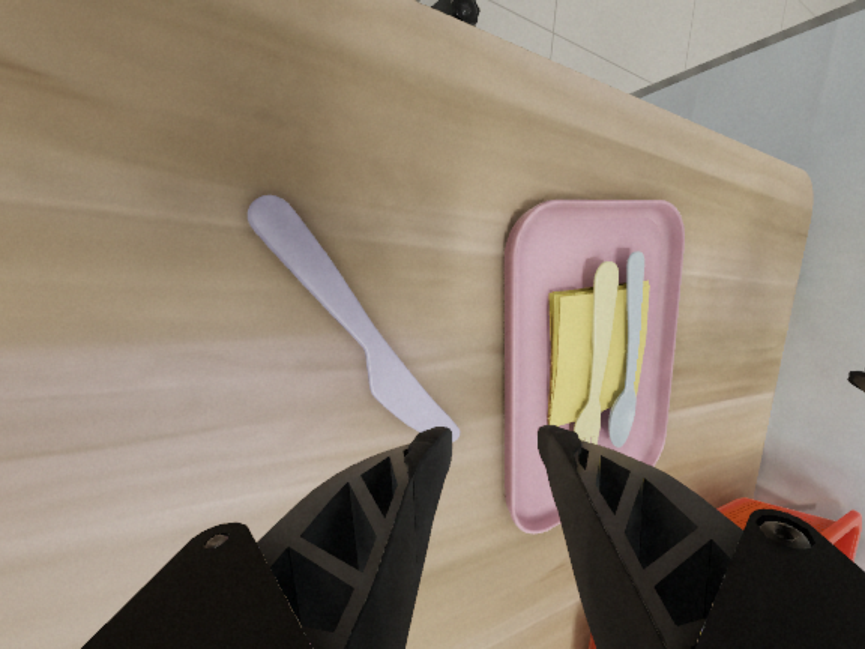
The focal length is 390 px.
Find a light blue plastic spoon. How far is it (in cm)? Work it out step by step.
Location: (617, 418)
Opposite edges: (618, 447), (640, 252)
Span in pixels = √((640 − 618)² + (447 − 252)²) = 196 px
Actual span ≈ 16.0 cm
Depth = focal length × actual span / span in pixels = 390 × 16.0 / 196 = 31.8 cm
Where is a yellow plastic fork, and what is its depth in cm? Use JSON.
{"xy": [607, 271], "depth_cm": 26.5}
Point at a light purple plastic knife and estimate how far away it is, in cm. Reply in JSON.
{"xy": [347, 308], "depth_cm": 20.0}
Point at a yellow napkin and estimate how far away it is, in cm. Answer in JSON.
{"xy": [574, 362], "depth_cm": 27.3}
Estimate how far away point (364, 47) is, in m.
0.187
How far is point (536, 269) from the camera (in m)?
0.258
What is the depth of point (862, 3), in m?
0.481
